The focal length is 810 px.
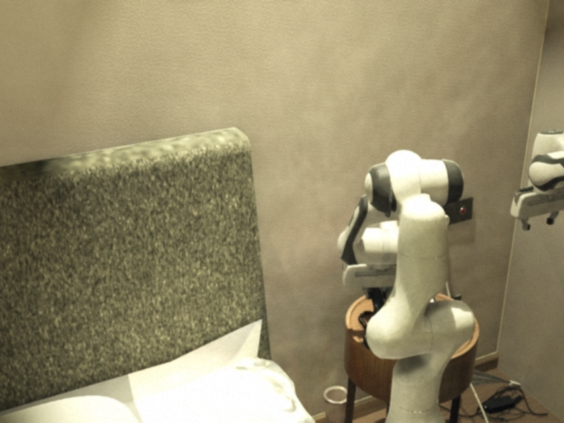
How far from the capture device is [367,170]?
95.87 inches

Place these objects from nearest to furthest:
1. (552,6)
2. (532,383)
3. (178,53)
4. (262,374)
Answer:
(178,53)
(262,374)
(552,6)
(532,383)

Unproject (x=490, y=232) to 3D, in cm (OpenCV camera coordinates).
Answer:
(72.9, 7.3, 280.2)

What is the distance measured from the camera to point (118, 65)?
1947 mm

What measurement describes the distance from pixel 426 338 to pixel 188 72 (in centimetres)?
88.3

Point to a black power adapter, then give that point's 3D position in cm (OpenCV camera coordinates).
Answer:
[503, 406], at (79.1, 69.6, 286.8)

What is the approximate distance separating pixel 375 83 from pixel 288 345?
86.8cm

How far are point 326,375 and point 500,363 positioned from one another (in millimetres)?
787

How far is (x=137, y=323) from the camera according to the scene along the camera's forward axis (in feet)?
6.72

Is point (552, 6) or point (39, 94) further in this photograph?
point (552, 6)

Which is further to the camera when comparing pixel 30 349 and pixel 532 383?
pixel 532 383

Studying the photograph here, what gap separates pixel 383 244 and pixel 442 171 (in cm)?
40.4

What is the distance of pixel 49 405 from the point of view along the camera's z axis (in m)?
1.84

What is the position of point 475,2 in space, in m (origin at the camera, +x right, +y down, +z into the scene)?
(0.570, -0.618, 2.373)

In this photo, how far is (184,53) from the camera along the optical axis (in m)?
2.01

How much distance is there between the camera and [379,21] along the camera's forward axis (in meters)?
2.24

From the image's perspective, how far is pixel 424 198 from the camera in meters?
1.73

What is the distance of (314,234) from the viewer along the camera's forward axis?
2438 mm
